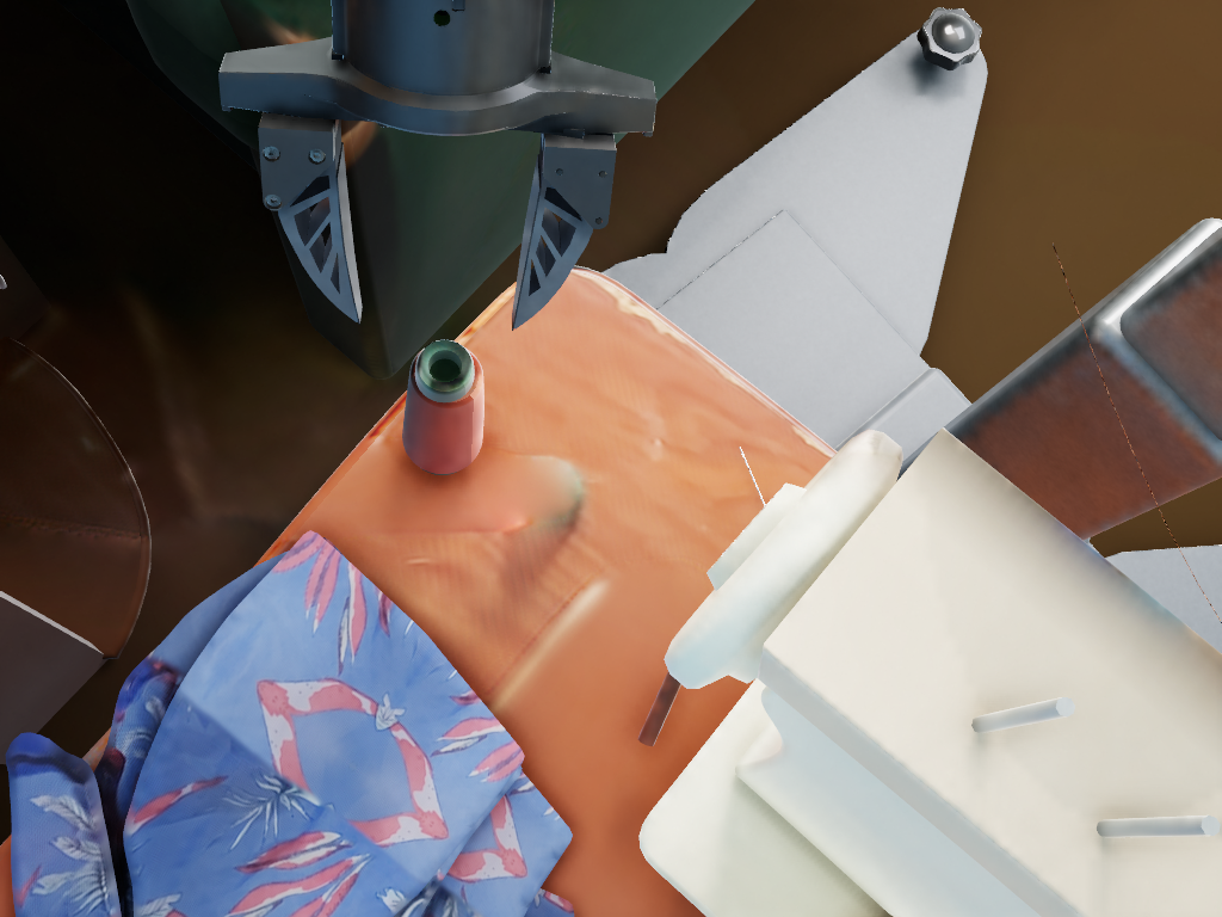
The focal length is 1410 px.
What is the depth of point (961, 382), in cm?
146.6
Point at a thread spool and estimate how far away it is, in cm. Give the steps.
Pixel: (454, 407)
Edges: (405, 405), (484, 410)
Apparent size = √((484 - 405)² + (410 - 405)²) = 79 px
Real size ≈ 3.2 cm
Depth = focal length × real size / apparent size = 1410 × 3.2 / 79 = 57.1 cm
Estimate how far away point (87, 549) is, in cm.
129.6
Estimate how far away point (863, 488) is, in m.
0.410
